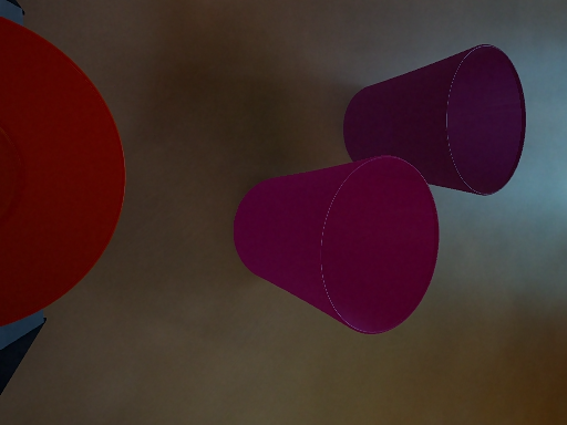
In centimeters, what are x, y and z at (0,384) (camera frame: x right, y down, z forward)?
(-7.2, 4.4, 12.7)

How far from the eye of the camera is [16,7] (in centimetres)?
13.6

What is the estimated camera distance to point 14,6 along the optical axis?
0.135m

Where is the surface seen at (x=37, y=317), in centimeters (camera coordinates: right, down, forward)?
(-7.2, 3.0, 14.4)

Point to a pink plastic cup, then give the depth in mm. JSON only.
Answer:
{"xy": [342, 232], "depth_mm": 283}

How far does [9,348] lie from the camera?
131mm

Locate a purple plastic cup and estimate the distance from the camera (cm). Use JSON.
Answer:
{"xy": [477, 128], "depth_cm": 30.6}

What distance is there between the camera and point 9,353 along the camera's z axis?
5.16 inches

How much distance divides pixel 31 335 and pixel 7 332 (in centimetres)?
1.3

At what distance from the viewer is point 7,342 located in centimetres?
12.9

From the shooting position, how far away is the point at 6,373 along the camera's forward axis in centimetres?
12.9

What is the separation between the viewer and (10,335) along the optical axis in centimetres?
13.1

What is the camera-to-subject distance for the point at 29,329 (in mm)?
140
